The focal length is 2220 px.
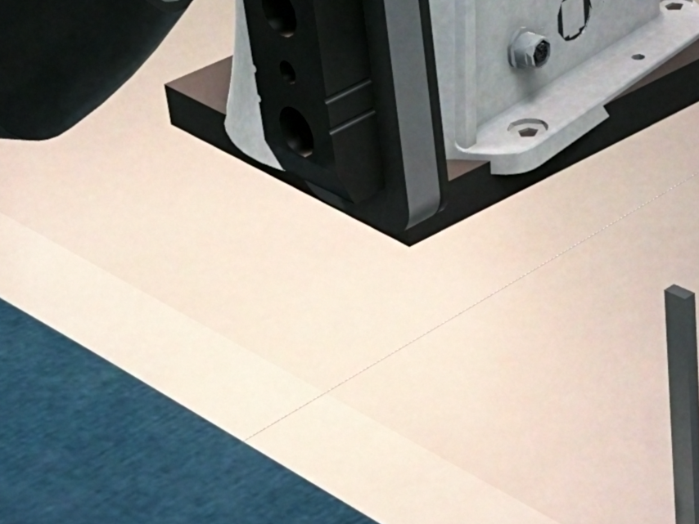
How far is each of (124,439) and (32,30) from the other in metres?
0.41

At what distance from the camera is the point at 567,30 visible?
941mm

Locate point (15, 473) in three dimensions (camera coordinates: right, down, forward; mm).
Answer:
(-117, 74, 778)

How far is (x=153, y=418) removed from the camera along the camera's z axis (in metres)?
0.80

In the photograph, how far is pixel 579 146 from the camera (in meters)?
0.93

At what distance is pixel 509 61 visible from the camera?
2.997 feet

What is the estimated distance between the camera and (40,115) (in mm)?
415

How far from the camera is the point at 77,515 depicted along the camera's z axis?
2.468 ft

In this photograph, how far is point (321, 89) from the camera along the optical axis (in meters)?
0.26

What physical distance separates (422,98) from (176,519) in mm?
497

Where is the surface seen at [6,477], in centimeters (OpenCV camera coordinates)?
(-12.0, 7.5, 77.6)

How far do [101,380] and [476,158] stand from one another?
185 mm

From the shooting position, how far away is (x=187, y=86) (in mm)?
994

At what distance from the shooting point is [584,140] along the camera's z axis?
931mm

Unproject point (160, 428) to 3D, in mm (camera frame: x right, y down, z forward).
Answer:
(-67, 60, 792)

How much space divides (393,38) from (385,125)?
12 mm

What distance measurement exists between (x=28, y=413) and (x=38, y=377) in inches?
0.94
